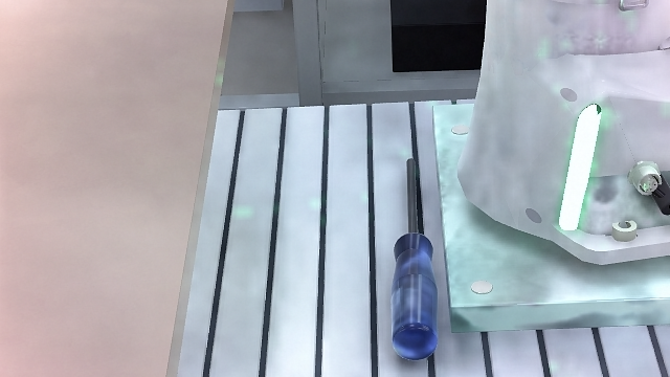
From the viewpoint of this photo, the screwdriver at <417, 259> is 77.4 centimeters away.
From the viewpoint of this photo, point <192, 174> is 61.4 centimeters away.
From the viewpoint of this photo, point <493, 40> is 75.3 centimeters away.
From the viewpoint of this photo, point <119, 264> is 55.7 centimeters away.
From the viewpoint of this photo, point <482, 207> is 78.7 centimeters away.
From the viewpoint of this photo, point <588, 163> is 73.0 centimeters away.
